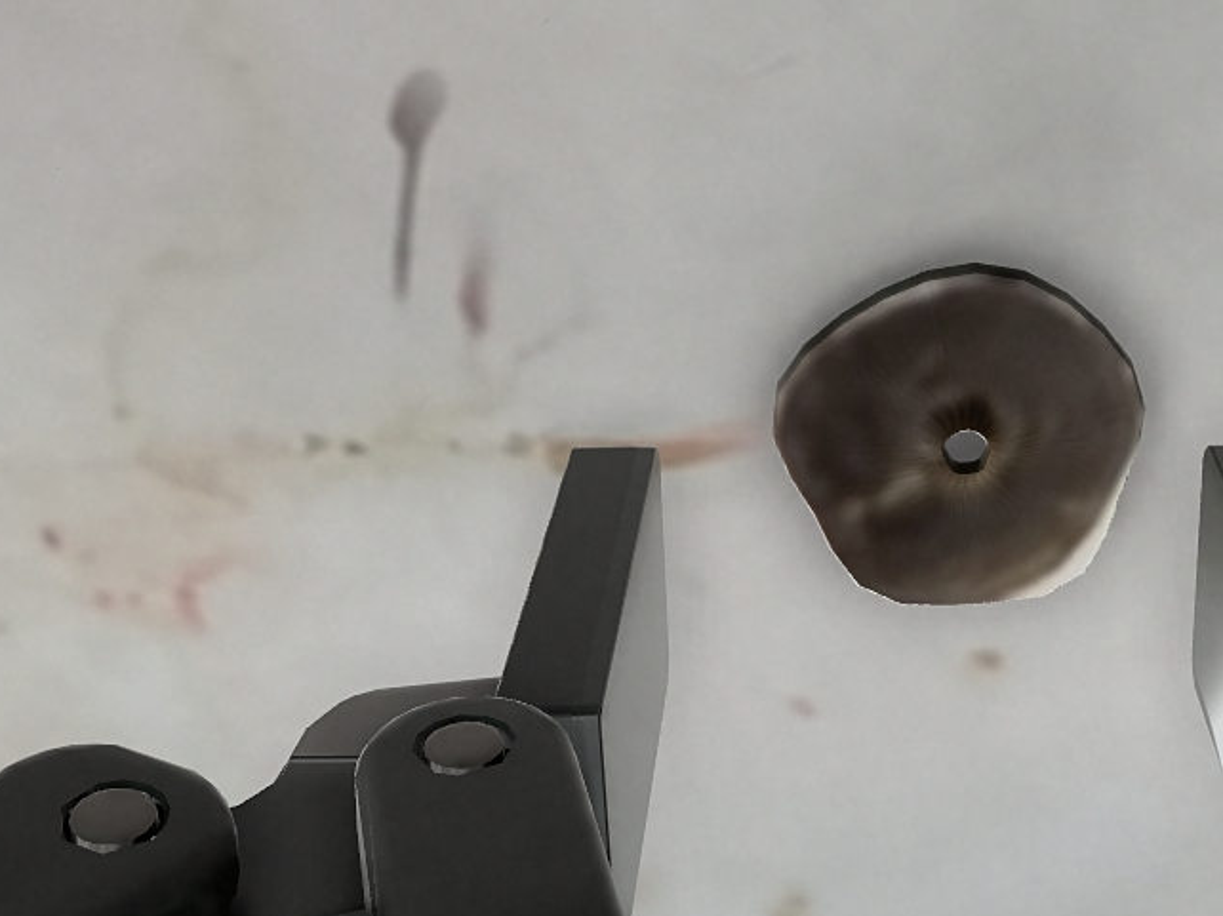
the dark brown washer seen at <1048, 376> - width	3.2 cm
